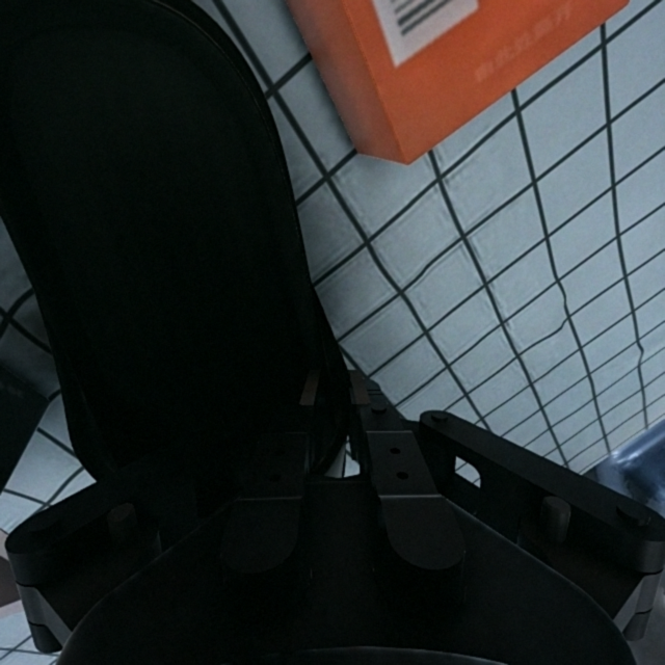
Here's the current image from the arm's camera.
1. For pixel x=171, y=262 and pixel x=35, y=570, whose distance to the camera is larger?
pixel x=171, y=262
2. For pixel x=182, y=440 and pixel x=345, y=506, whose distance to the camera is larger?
pixel x=182, y=440
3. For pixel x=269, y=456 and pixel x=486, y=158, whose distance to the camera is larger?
pixel x=486, y=158
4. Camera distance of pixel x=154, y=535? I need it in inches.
3.0 in
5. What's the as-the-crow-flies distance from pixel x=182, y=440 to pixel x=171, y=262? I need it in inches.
2.5 in
